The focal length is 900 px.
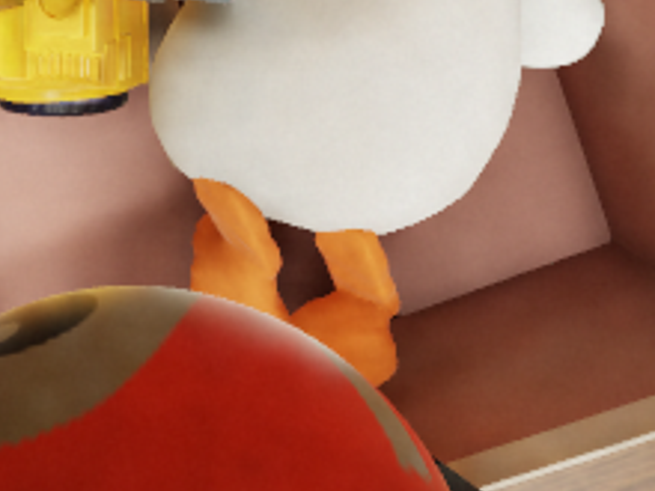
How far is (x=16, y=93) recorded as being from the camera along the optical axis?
0.205 meters

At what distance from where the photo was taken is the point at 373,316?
0.233 meters

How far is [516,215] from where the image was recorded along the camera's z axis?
281 millimetres

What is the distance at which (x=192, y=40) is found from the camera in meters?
0.186

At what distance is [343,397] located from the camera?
7.3 cm

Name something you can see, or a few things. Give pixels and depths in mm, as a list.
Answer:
- yellow toy truck [66, 19]: 178 mm
- white plush duck [394, 108]: 183 mm

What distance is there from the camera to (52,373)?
65mm

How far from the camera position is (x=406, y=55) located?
0.180m
